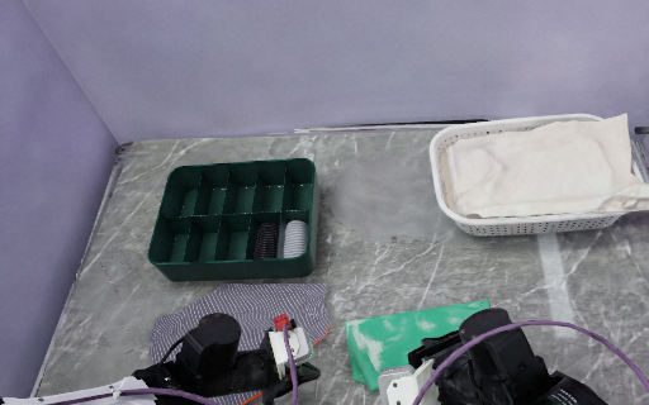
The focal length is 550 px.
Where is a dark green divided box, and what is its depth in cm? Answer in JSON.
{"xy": [205, 205], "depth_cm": 114.8}
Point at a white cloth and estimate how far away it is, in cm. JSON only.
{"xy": [529, 171], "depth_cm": 100.9}
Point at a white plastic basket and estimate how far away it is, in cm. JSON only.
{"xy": [436, 141], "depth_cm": 108.2}
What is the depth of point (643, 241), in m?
0.98
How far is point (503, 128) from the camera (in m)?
1.09
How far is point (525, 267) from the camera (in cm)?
98.5
